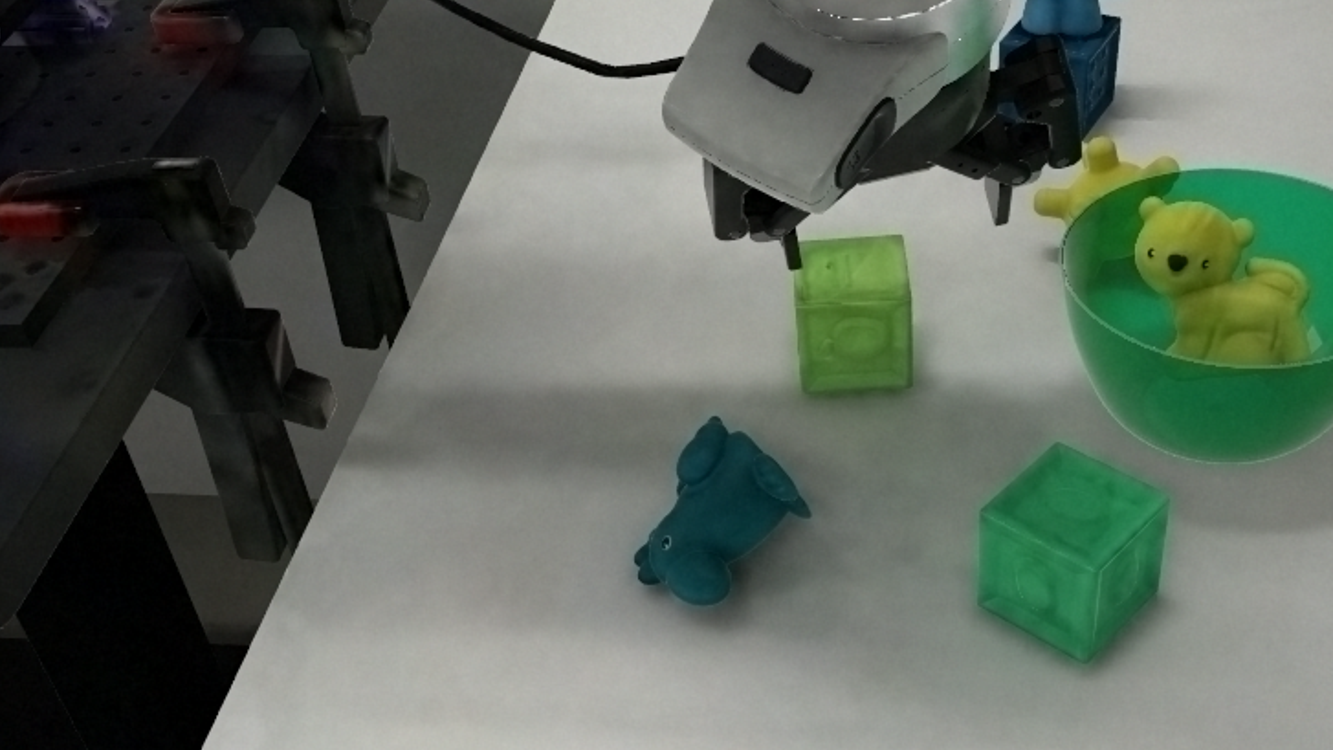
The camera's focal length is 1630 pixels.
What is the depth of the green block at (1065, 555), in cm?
64.8
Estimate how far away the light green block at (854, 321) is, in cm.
78.3
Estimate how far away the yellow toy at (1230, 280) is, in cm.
71.4
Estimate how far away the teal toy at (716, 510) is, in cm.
71.1
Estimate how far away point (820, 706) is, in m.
0.64
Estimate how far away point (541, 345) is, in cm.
83.0
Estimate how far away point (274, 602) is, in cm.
70.3
